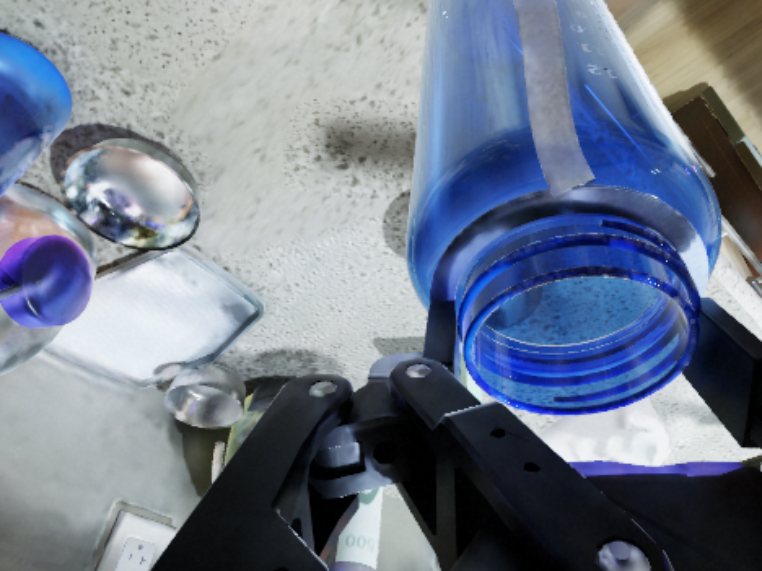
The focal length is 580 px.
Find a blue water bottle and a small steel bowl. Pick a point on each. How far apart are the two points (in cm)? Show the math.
Blue water bottle: pixel (559, 194), depth: about 13.9 cm
Small steel bowl: pixel (100, 186), depth: about 52.2 cm
Difference in the image plane: about 33.5 cm
Depth difference = 52.2 - 13.9 = 38.3 cm
Total distance = sqrt(difference in the image plane^2 + depth difference^2) = sqrt(33.5^2 + 38.3^2) = 50.9 cm
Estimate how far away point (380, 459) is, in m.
0.114
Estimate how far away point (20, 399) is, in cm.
62.6
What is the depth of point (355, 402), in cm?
11.6
